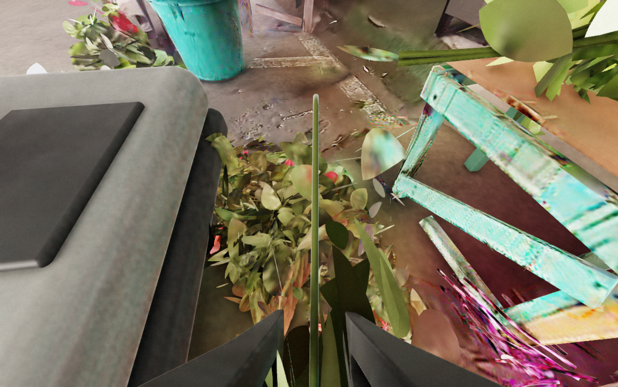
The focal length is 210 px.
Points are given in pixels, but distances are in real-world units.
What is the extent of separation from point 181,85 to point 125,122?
0.371ft

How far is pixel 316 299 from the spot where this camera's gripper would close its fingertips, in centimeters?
1.0

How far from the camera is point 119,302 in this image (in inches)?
6.30

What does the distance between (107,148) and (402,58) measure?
0.30m

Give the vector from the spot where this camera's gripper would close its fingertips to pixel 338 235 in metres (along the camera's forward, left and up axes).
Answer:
(0.032, -0.014, 0.028)

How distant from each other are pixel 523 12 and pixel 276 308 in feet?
1.19

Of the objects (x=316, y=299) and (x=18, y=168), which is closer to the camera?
(x=316, y=299)

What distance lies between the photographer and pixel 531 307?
0.782 feet

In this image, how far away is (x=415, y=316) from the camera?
27.9cm

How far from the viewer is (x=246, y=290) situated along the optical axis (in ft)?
0.99

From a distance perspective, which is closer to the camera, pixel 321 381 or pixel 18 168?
pixel 321 381

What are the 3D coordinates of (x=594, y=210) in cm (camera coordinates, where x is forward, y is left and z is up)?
(15.8, -21.2, -1.2)

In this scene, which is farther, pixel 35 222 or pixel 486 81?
pixel 486 81

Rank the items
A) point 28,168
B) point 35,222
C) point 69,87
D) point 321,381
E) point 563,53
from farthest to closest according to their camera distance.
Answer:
point 69,87, point 28,168, point 35,222, point 563,53, point 321,381

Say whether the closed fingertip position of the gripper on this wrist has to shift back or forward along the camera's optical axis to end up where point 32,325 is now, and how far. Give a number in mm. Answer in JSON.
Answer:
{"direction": "forward", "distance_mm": 49}

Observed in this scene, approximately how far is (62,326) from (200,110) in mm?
291

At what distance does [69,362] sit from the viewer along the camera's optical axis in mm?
130

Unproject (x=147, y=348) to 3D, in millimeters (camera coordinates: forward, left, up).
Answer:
(192, 146, -139)

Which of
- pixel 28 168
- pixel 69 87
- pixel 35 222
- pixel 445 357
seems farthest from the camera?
pixel 69 87

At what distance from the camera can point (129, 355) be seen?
0.16 m

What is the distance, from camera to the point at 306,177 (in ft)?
1.11

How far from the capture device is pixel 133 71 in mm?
316

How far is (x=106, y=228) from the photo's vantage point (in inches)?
6.81

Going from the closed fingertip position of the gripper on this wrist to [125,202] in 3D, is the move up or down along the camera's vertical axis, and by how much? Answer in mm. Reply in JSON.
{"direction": "up", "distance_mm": 42}

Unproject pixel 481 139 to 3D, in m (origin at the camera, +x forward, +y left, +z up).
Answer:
(0.227, -0.184, 0.058)

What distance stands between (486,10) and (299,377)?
0.28m

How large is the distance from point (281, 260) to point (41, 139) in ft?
0.99
